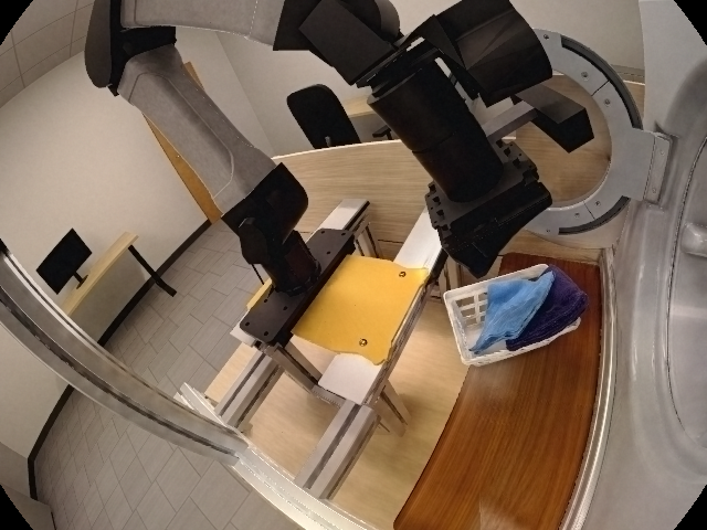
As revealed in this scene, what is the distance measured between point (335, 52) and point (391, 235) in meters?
0.446

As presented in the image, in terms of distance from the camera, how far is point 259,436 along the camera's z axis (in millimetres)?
471

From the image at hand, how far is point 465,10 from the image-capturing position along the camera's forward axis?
0.355ft

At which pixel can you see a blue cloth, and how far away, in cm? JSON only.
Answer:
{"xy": [524, 295], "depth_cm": 29.2}

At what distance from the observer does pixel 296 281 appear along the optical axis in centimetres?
34.6

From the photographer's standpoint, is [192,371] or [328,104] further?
[192,371]

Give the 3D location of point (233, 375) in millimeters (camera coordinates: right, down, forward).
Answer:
(-284, 263, 604)

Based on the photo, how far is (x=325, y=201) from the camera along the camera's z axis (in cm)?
59.2

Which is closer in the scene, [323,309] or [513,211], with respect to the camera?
[513,211]

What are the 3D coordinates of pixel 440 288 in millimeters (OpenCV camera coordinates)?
(166, 45, 529)

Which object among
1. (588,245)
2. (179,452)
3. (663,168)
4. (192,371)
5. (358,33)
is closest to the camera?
(358,33)

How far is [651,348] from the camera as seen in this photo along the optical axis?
16.2cm

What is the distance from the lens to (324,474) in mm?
250

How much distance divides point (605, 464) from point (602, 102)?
33.2cm

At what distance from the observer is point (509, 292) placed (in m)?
0.314

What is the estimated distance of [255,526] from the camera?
84.7 cm

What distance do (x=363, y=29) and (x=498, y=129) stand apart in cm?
11.9

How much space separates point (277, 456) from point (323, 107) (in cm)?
167.8
